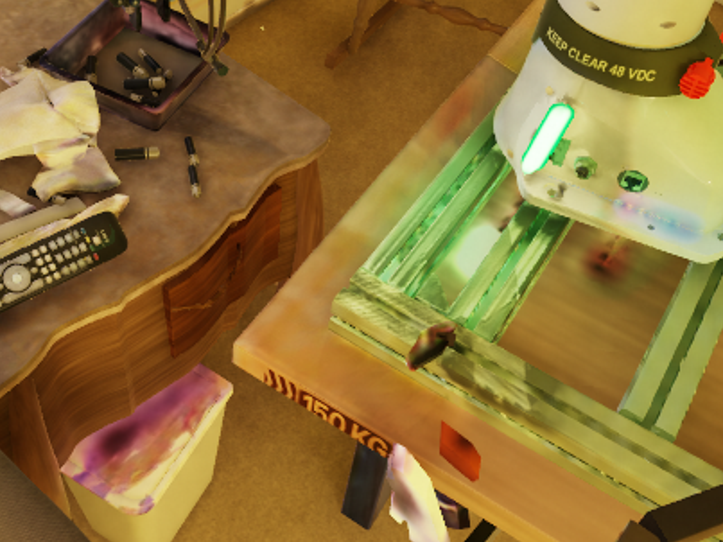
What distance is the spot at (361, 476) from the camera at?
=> About 1353 mm
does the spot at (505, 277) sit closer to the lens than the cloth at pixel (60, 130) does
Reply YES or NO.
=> YES
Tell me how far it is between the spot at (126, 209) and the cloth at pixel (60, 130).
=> About 111 mm
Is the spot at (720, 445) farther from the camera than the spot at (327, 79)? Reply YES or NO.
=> NO
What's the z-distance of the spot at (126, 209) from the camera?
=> About 1041 mm
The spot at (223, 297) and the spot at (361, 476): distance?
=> About 360 mm
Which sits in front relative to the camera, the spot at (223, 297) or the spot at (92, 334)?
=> The spot at (92, 334)
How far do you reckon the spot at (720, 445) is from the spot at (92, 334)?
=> About 631 mm
